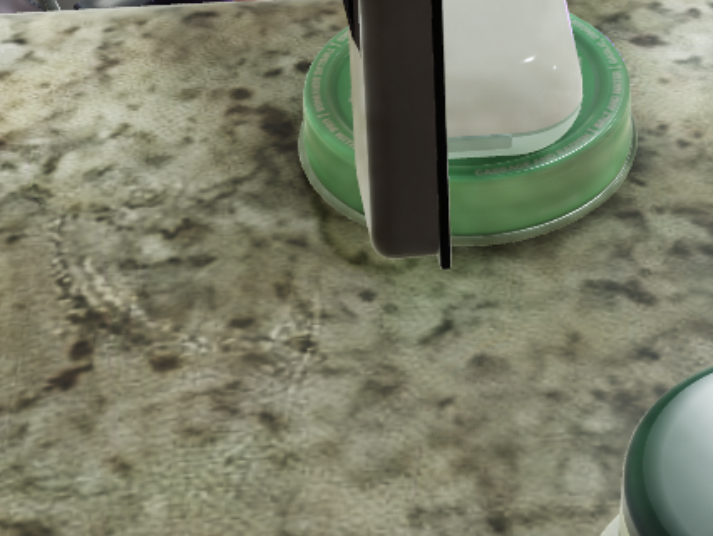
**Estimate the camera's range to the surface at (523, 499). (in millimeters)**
Estimated at 342mm.

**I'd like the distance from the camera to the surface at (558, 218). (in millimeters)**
I'd say 396mm.

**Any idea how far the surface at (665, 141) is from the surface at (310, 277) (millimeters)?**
87mm or so.

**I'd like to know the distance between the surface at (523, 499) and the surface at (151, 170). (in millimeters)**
Close to 125mm.

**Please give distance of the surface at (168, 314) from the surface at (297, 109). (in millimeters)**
That's roughly 72mm.

